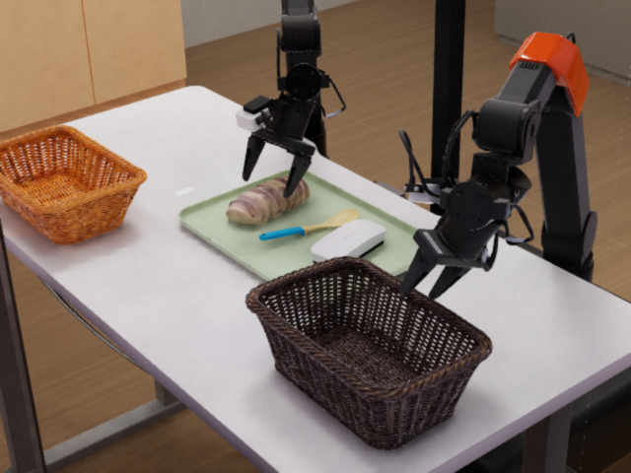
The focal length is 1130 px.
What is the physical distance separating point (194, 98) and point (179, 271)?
0.689m

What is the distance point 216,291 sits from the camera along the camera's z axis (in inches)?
65.57

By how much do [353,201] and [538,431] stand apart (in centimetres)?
53.1

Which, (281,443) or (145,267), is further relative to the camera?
(145,267)

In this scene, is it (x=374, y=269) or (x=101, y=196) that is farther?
(x=101, y=196)

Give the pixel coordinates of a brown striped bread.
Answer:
(261, 206)

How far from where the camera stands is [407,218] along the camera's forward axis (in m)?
1.846

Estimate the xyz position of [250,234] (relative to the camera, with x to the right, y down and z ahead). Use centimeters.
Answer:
(-10.3, -0.4, 180.1)

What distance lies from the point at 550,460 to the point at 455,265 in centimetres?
35.4

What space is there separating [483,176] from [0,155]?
965 millimetres

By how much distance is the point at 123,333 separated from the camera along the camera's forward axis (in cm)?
157.5

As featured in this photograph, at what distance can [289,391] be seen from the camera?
1450 millimetres

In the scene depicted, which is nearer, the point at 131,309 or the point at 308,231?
the point at 131,309

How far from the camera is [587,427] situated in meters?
2.141

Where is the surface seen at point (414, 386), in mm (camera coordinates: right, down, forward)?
(112, 170, 1276)

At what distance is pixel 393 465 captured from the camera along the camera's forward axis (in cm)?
132.2

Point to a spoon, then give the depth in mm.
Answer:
[351,213], 1836 mm

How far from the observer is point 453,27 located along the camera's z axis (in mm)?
1850

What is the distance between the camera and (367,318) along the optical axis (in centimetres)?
153.0
